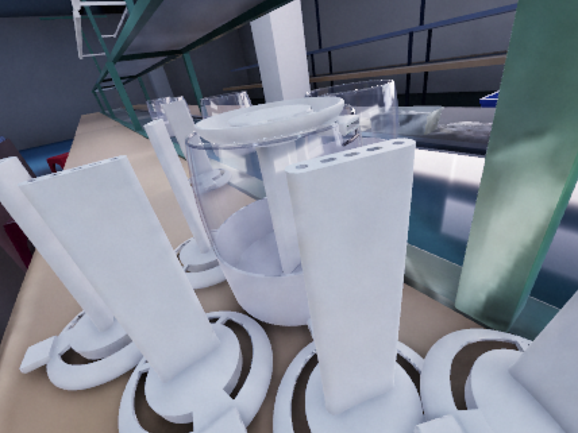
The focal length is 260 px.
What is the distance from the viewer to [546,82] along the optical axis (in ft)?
0.375

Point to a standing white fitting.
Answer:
[354, 394]

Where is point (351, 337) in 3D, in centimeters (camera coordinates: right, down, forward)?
(2.9, 5.7, 11.8)

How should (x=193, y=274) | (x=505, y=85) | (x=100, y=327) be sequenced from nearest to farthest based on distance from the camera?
(x=505, y=85)
(x=100, y=327)
(x=193, y=274)

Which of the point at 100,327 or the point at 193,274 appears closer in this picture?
the point at 100,327

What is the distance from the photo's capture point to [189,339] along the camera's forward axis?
0.611 ft

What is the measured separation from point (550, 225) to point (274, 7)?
1.044 meters

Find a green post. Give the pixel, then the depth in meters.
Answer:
(548, 93), 0.115 meters

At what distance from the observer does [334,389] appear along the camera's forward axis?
0.136m

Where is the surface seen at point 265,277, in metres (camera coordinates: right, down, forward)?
(-0.018, 0.047, 0.198)

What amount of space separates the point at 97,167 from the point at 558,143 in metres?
0.222

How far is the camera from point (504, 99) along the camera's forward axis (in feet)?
0.423

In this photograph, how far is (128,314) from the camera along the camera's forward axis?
15.7 centimetres

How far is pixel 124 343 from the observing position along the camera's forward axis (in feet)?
0.795

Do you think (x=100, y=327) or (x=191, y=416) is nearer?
(x=191, y=416)

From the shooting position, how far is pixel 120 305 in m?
0.153

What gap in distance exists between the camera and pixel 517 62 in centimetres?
11.9

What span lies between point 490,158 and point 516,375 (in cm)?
12.3

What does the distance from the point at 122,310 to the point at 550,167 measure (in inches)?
9.67
